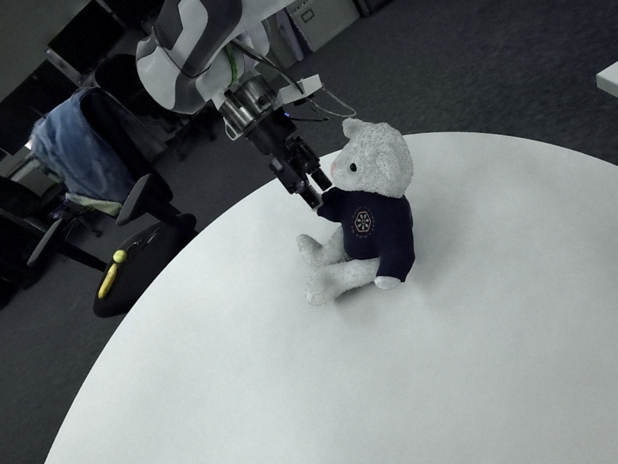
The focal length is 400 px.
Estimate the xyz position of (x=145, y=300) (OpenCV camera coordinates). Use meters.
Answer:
(-0.410, 0.172, 0.992)

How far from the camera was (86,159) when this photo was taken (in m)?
1.599

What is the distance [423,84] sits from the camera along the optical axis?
2179mm

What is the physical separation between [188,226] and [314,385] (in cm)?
112.7

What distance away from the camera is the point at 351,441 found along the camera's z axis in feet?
1.666

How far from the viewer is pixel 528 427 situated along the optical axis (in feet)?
1.364

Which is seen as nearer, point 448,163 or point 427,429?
point 427,429

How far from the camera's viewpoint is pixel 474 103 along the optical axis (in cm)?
186.5

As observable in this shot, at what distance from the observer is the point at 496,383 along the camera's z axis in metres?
0.456

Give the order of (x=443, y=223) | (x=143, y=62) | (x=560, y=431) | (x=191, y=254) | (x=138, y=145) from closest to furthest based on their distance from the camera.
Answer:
1. (x=560, y=431)
2. (x=143, y=62)
3. (x=443, y=223)
4. (x=191, y=254)
5. (x=138, y=145)

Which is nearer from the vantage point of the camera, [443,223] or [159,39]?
[159,39]

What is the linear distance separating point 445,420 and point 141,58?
1.819 ft

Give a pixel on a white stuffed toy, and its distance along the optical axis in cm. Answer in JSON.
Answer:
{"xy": [372, 219], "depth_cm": 58.2}

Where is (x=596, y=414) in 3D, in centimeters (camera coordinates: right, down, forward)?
(28.6, 18.1, 39.2)

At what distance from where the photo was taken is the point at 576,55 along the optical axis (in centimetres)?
168.7

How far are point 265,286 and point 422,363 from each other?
13.98 inches

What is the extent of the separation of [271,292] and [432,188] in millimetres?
351

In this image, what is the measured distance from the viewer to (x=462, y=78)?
2.023m
